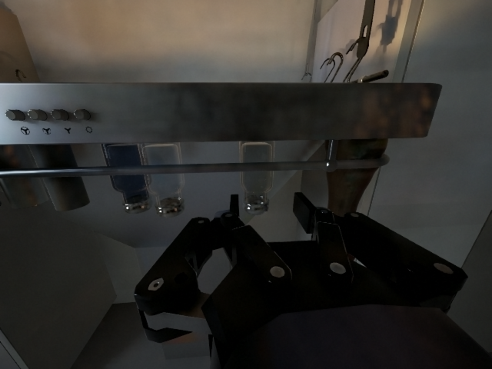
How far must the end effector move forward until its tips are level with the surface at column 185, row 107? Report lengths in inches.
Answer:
0.5 in
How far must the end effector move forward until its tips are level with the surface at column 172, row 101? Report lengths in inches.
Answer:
0.5 in
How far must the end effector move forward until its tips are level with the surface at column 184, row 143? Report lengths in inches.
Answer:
4.1 in
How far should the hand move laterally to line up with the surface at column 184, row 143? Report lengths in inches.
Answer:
left 4.0 in
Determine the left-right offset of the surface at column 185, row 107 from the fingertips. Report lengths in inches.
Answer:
left 2.8 in
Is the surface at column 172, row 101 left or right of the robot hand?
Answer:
left
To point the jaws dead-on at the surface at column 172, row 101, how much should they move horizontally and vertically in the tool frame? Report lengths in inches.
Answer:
left 3.2 in and up 3.6 in
